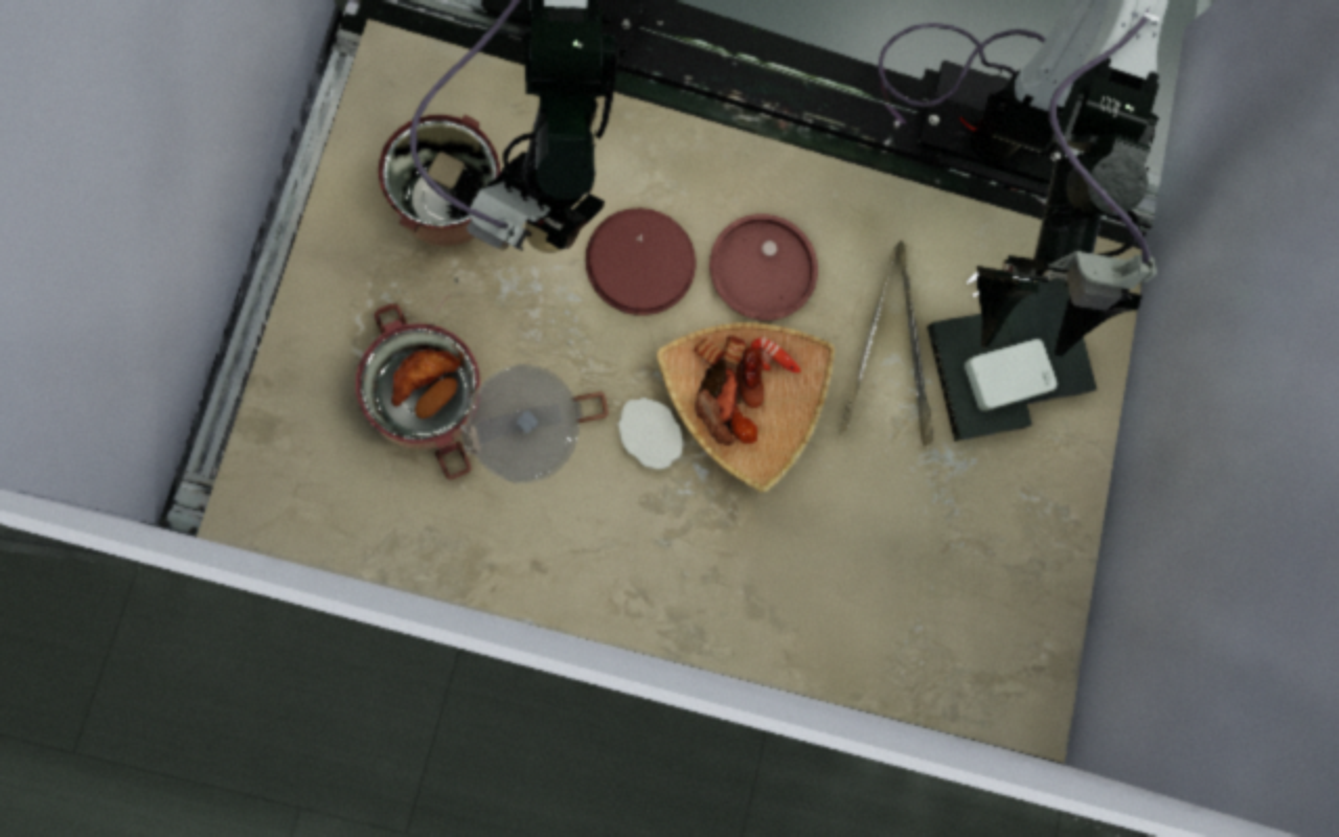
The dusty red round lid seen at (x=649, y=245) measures 14 cm across.
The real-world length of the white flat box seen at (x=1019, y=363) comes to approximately 11 cm.
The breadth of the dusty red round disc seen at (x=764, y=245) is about 14 cm.
